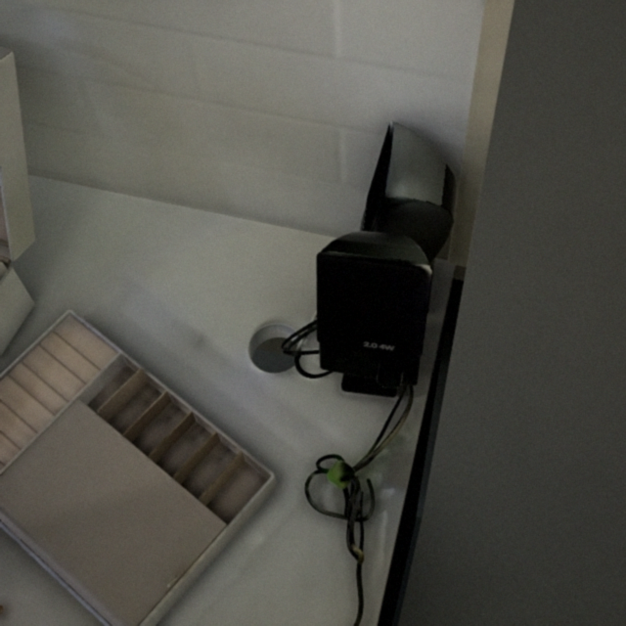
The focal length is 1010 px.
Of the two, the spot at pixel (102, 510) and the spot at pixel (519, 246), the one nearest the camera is the spot at pixel (102, 510).
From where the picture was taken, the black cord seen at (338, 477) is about 0.72 m away.
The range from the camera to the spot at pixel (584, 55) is 1.88 m.
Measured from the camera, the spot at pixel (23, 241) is 0.78 m away.
